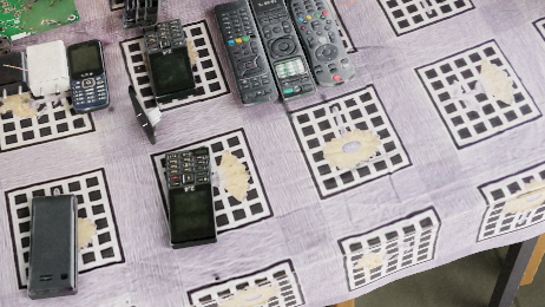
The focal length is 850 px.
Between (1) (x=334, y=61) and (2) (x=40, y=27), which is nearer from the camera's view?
(1) (x=334, y=61)

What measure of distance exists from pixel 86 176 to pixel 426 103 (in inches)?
17.58

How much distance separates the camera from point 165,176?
1076mm

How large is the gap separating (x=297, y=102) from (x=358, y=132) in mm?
94

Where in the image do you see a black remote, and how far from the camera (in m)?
(242, 40), 1.161 m

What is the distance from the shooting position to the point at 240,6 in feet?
3.924

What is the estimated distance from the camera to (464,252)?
3.693ft

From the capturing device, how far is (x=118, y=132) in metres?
1.119

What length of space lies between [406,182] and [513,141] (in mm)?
150

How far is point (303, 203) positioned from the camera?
1037 mm

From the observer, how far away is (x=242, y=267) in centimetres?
99.7

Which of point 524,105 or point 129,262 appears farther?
point 524,105

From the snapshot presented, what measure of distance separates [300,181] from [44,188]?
1.056 ft

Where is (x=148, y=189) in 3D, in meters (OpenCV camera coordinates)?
(-0.155, 0.045, 1.068)

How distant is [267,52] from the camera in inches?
45.19

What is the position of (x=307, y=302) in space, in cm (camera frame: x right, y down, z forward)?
(4.5, 19.1, 109.6)

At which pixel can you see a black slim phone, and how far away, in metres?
(58, 224), 1.031 metres

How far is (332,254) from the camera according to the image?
99.6 centimetres

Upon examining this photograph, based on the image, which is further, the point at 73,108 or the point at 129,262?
the point at 73,108
